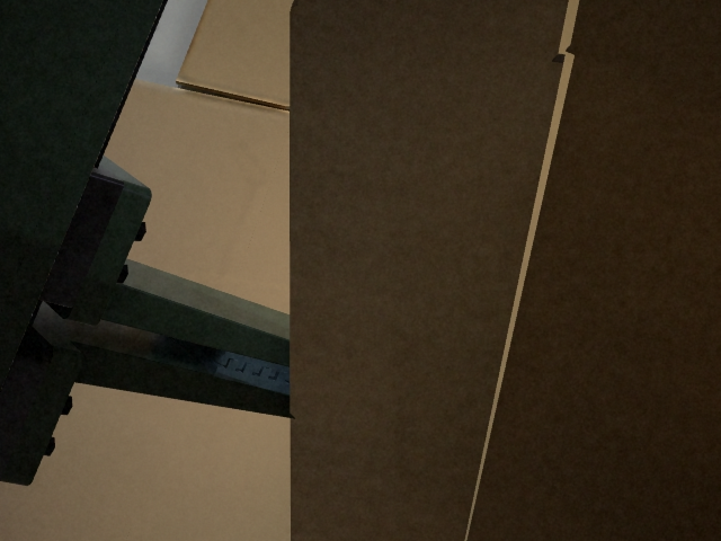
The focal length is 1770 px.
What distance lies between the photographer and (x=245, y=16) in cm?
61.0

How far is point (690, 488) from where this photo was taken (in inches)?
12.32

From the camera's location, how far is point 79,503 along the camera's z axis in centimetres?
51.5

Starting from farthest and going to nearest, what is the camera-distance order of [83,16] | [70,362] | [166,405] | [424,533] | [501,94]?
1. [166,405]
2. [424,533]
3. [70,362]
4. [83,16]
5. [501,94]

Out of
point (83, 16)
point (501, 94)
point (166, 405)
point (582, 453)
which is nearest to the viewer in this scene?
point (501, 94)

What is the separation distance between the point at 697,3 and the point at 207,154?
365 millimetres

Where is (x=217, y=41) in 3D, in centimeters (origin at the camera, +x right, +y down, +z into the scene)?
(-4.9, -7.8, 60.4)

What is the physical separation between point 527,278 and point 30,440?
90 mm

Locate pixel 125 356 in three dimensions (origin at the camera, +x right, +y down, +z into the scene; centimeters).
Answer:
(-4.2, 1.5, 31.7)

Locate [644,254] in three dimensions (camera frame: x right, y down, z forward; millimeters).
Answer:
(44, -3, 271)

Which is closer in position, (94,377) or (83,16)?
(83,16)

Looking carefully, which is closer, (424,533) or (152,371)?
(152,371)

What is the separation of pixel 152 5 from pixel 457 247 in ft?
0.206

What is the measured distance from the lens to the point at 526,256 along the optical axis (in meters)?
0.560

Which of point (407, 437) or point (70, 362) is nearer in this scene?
point (70, 362)

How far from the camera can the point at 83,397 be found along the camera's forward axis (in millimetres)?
533

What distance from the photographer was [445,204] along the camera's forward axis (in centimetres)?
28.0

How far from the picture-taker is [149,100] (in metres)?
0.591

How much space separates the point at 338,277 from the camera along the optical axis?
0.302m

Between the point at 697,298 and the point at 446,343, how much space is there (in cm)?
5.5

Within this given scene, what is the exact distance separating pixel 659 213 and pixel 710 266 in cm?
1.2

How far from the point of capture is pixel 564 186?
26.9 cm

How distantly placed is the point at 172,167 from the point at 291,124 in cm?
31.0
